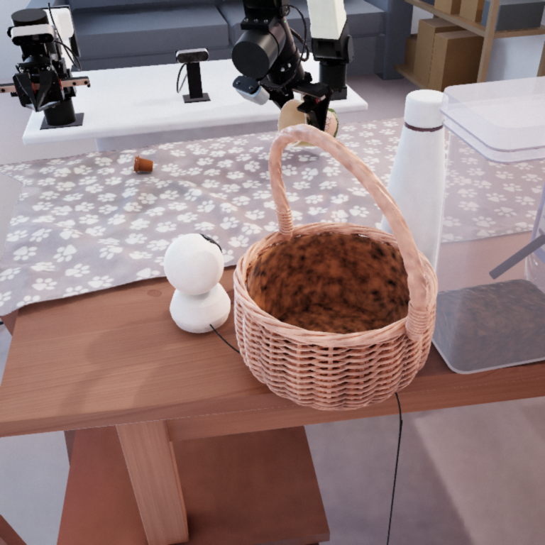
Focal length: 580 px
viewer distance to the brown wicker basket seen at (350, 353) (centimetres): 50.9
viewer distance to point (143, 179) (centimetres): 101.4
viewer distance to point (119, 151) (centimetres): 112.6
